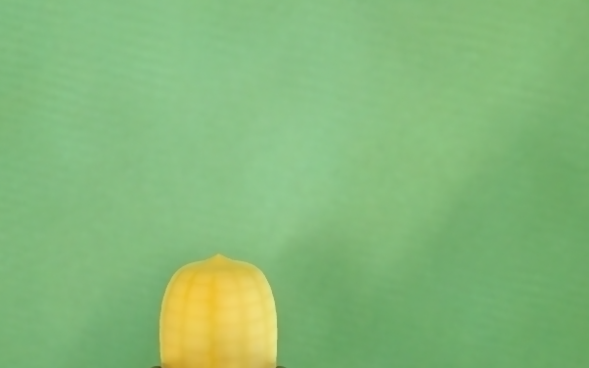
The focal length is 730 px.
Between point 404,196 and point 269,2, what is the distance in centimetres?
4.6

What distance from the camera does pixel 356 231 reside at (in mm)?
145

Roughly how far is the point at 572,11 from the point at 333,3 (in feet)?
0.151

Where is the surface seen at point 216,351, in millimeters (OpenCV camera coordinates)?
(-11, 24, 103)

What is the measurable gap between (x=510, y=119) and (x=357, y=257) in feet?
0.132

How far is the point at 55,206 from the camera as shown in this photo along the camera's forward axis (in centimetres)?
14.5

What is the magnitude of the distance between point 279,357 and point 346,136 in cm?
4.6

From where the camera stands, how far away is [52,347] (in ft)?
0.481

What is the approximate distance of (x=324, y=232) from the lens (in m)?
0.145

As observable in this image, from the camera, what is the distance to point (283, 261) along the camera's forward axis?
0.145m

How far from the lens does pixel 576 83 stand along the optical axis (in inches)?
5.65

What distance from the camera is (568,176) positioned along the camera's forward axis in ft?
0.473

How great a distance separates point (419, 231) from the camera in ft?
0.476

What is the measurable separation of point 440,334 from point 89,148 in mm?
79

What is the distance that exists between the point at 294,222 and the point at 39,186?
5.2 centimetres

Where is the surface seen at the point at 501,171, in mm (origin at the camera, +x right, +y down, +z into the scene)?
(40, -2, 144)

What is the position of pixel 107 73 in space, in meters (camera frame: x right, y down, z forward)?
(-0.037, -0.022, 0.144)

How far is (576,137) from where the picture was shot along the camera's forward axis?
0.473 ft
